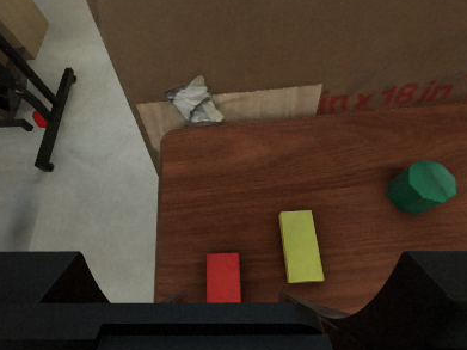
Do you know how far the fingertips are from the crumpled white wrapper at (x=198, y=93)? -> 8.6 in
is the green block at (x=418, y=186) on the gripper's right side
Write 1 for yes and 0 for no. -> 1
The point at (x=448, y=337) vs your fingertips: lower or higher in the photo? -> lower
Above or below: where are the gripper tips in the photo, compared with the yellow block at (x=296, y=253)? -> below
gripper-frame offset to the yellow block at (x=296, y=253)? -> right by 2.3 in, then down by 1.7 in, then forward by 3.1 in
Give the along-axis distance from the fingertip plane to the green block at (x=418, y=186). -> 3.9 in
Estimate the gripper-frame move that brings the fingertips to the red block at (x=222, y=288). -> left by 0.3 in, then down by 2.5 in, then forward by 2.4 in
